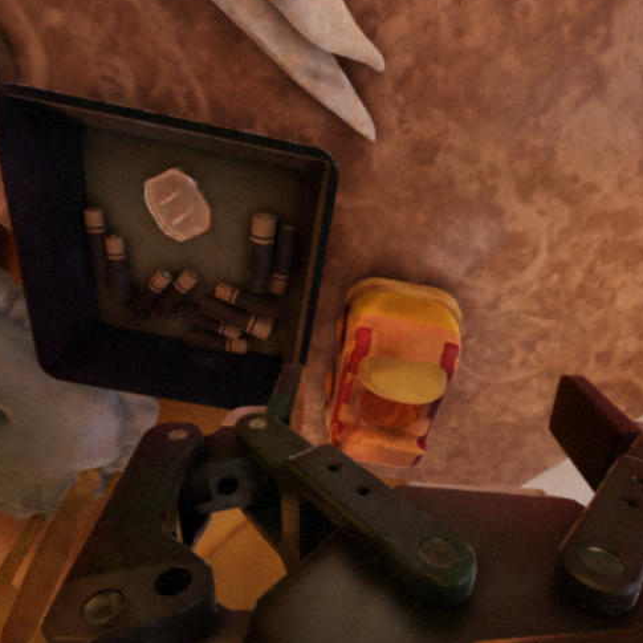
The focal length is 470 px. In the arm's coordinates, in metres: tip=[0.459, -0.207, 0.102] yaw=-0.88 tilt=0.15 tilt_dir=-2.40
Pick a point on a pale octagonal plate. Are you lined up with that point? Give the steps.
Pale octagonal plate: pixel (176, 203)
Going straight down, the gripper lands at: (393, 244)
Offset right in the image ~ -0.137 m
Offset up in the image ~ 0.023 m
Image right, in the arm's axes = (cos(yaw), sin(yaw)) = (cos(-0.88), sin(-0.88)) = (0.637, -0.771)
Image up, in the arm's axes = (-sin(yaw), cos(yaw)) = (0.771, 0.637)
Move = offset right * image right + offset up * image up = -0.137 * (0.637, -0.771) + 0.023 * (0.771, 0.637) = (-0.070, 0.120) m
New position = tip + move = (0.459, -0.207) + (-0.070, 0.120) = (0.389, -0.087) m
Length of the move = sqrt((-0.070)**2 + 0.120**2) = 0.139 m
Lined up (within 0.02 m)? 0.139 >= 0.02, so no
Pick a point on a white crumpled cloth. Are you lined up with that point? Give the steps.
White crumpled cloth: pixel (284, 24)
Going straight down, the gripper lands at: (393, 244)
Offset right in the image ~ -0.065 m
Offset up in the image ~ 0.112 m
Image right, in the arm's axes = (cos(yaw), sin(yaw)) = (cos(-0.88), sin(-0.88)) = (0.637, -0.771)
Image up, in the arm's axes = (-sin(yaw), cos(yaw)) = (0.771, 0.637)
Move = offset right * image right + offset up * image up = -0.065 * (0.637, -0.771) + 0.112 * (0.771, 0.637) = (0.045, 0.121) m
New position = tip + move = (0.459, -0.207) + (0.045, 0.121) = (0.504, -0.086) m
Length of the move = sqrt(0.045**2 + 0.121**2) = 0.129 m
Lined up (within 0.02 m)? 0.129 >= 0.02, so no
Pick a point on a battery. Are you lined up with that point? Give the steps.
Battery: pixel (161, 302)
Going straight down, the gripper lands at: (393, 244)
Offset right in the image ~ -0.155 m
Offset up in the image ~ -0.042 m
Image right, in the arm's axes = (cos(yaw), sin(yaw)) = (cos(-0.88), sin(-0.88)) = (0.637, -0.771)
Image up, in the arm's axes = (-sin(yaw), cos(yaw)) = (0.771, 0.637)
Move = offset right * image right + offset up * image up = -0.155 * (0.637, -0.771) + (-0.042) * (0.771, 0.637) = (-0.131, 0.093) m
New position = tip + move = (0.459, -0.207) + (-0.131, 0.093) = (0.328, -0.114) m
Length of the move = sqrt((-0.131)**2 + 0.093**2) = 0.161 m
Lined up (within 0.02 m)? 0.161 >= 0.02, so no
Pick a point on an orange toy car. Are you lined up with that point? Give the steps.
Orange toy car: pixel (374, 361)
Going straight down, the gripper lands at: (393, 244)
Offset right in the image ~ -0.011 m
Offset up in the image ~ -0.054 m
Image right, in the arm's axes = (cos(yaw), sin(yaw)) = (cos(-0.88), sin(-0.88)) = (0.637, -0.771)
Image up, in the arm's axes = (-sin(yaw), cos(yaw)) = (0.771, 0.637)
Move = offset right * image right + offset up * image up = -0.011 * (0.637, -0.771) + (-0.054) * (0.771, 0.637) = (-0.049, -0.026) m
New position = tip + move = (0.459, -0.207) + (-0.049, -0.026) = (0.410, -0.233) m
Length of the move = sqrt((-0.049)**2 + (-0.026)**2) = 0.055 m
Lined up (within 0.02 m)? 0.055 >= 0.02, so no
